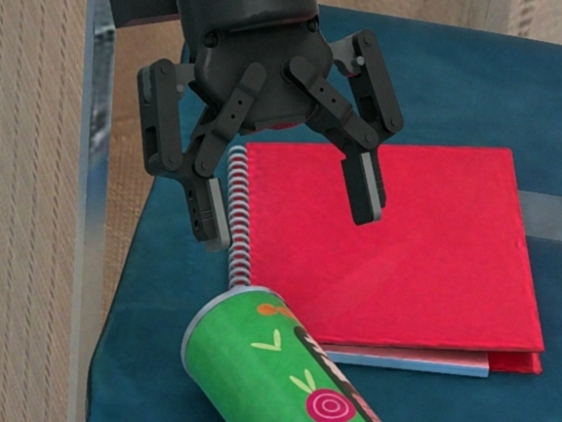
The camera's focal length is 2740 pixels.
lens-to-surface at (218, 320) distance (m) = 1.50
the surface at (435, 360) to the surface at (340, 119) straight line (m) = 0.18
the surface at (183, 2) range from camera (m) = 1.47
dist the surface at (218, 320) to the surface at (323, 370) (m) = 0.07
